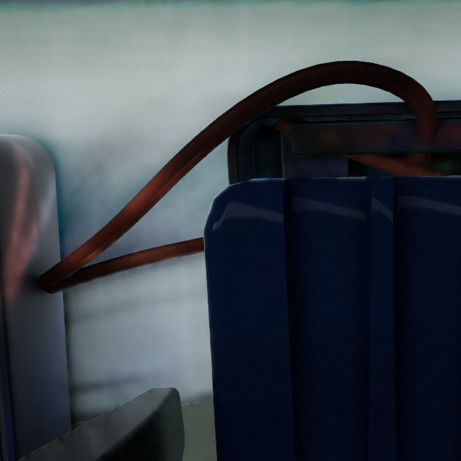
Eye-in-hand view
**If the gripper moves 5 centimetres in the direction it points, is it still short of the open black power bank @ (33,412), or not? Write 1 for yes and 0 for no.**
0

**Determine the lateral and vertical displacement of the end effector required to align it with the open black power bank @ (33,412) in the gripper's own frame. (Unit: cm) A rough figure will do. Leave out the unit. Count right and up as positive.**
(-7, -2)

